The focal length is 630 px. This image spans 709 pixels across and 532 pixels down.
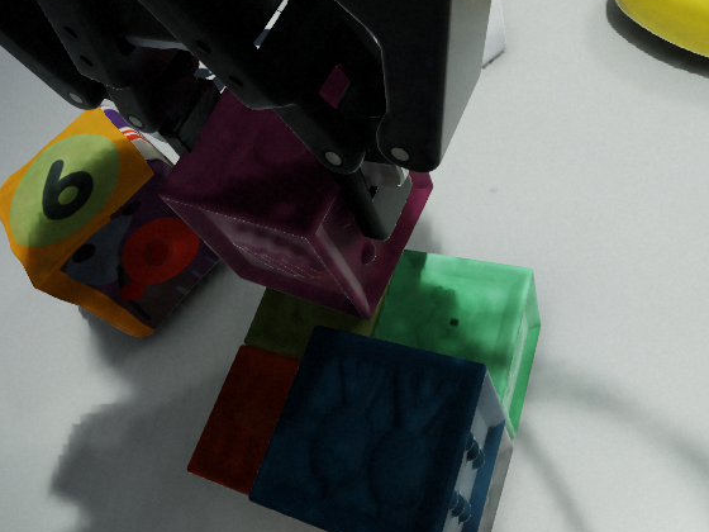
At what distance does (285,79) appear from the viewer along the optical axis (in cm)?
12.4

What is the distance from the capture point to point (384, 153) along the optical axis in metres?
0.133

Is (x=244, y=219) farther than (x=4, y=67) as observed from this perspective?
No

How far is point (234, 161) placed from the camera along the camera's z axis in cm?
17.7

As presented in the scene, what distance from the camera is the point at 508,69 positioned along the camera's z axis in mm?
357

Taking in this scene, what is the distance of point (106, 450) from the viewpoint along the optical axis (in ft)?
1.049

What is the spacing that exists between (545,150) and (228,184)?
0.203 m

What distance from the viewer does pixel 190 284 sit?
33.8 centimetres

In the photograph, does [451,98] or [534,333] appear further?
[534,333]

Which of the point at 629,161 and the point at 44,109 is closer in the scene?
the point at 629,161

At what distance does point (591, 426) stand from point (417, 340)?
82mm

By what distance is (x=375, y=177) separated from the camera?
0.155 m

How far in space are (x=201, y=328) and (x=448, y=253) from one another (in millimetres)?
137

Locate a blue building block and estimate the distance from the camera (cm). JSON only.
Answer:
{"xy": [372, 409], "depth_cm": 17.7}

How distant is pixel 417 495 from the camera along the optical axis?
0.530ft

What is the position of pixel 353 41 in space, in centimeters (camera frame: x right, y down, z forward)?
(0.0, -5.0, 14.0)

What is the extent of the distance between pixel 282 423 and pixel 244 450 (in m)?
0.069

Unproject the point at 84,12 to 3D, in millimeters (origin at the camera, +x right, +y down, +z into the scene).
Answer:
(-55, -52, 127)
